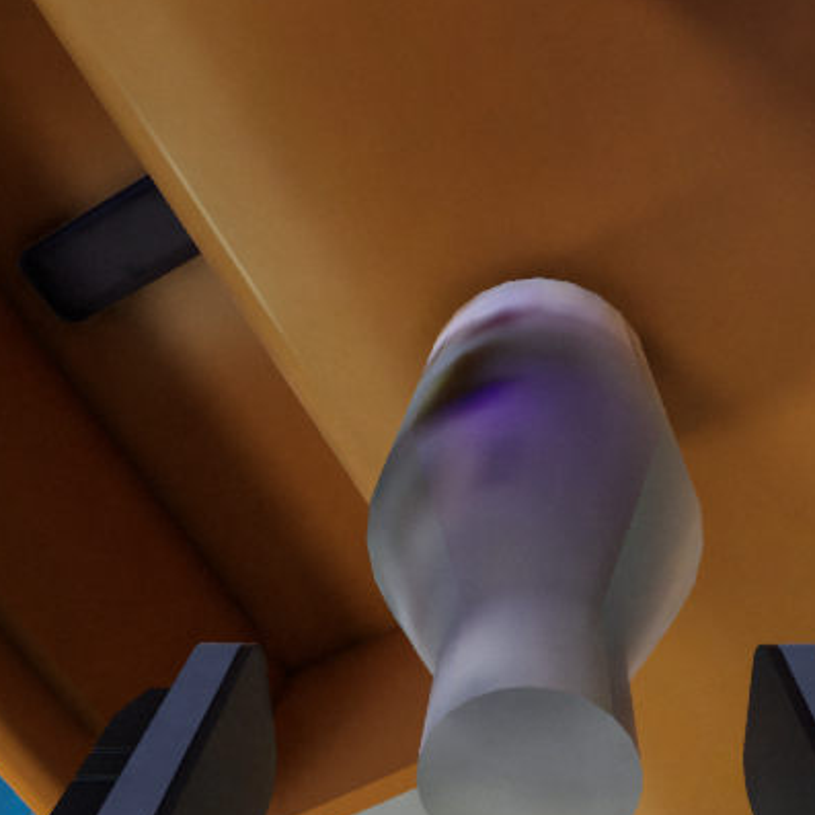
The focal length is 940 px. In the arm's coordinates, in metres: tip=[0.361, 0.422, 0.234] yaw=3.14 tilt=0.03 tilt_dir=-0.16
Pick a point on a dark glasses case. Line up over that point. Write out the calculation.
Dark glasses case: at (79, 265)
Going straight down, the gripper lands at: (527, 376)
Gap right in the picture: about -0.196 m
Gap up in the picture: about -0.002 m
Picture right, in the arm's axes = (cos(yaw), sin(yaw)) = (cos(3.14), sin(3.14)) = (-1.000, 0.002)
Picture up, in the arm's axes = (-sin(yaw), cos(yaw)) = (-0.002, -1.000)
Move = gap right * picture right + gap up * picture up = -0.196 * (-1.000, 0.002) + (-0.002) * (-0.002, -1.000) = (0.196, 0.002) m
Target = tip + move = (0.361, 0.422) + (0.196, 0.002) = (0.557, 0.424) m
Length of the move = sqrt(0.196^2 + 0.002^2) = 0.196 m
Lined up already (within 0.02 m)? 0.196 >= 0.02, so no
